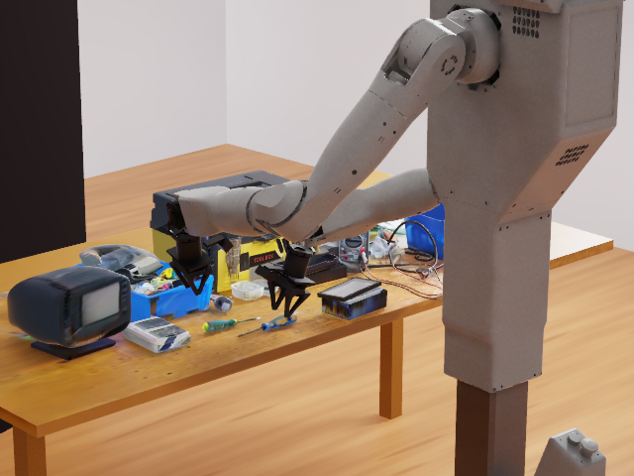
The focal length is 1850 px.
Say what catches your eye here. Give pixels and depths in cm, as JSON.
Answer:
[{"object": "blue screwdriver", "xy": [266, 325], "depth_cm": 440.3}, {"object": "monitor", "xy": [98, 296], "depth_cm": 421.3}]

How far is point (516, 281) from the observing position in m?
4.010

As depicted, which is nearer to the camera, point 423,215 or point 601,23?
point 601,23

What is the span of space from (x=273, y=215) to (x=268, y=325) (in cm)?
67.4

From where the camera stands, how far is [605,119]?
3814 mm

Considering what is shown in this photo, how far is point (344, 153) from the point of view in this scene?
3.734 meters

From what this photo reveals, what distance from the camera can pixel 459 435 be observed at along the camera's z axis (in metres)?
4.188

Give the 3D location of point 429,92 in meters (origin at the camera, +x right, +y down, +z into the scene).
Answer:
(0.228, -0.294, 3.753)

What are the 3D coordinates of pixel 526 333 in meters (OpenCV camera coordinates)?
(0.461, 0.210, 4.074)

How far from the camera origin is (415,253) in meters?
4.959

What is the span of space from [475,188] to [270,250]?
92.3cm

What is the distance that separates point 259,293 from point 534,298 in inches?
33.00

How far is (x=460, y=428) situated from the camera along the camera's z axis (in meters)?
4.180

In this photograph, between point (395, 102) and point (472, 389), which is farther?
point (472, 389)

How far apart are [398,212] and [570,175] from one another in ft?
1.683

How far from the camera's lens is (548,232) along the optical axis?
4042 mm

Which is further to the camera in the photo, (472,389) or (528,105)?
(472,389)

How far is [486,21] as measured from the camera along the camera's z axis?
12.467ft
